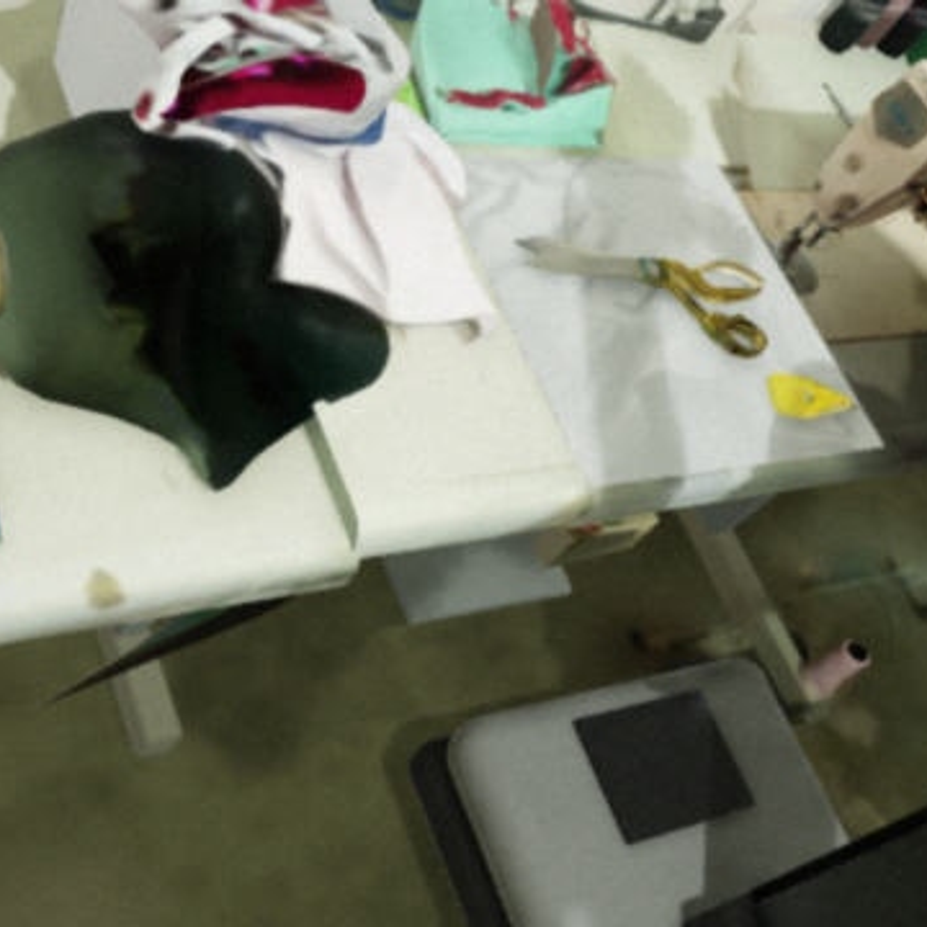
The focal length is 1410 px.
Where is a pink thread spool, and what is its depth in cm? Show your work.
Location: (825, 673)
Opposite edges: (816, 689), (869, 651)
Size in the image = √((869 - 816)² + (689 - 651)²) = 65 px
True size ≈ 9.0 cm
Depth = focal length × true size / size in the image = 1410 × 9.0 / 65 = 195.2 cm
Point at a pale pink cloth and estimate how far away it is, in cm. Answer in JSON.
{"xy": [395, 222], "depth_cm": 103.8}
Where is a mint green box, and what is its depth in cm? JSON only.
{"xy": [495, 42], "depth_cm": 127.6}
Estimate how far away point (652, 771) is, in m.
1.61
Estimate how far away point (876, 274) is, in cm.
136.7
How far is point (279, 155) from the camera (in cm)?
97.4
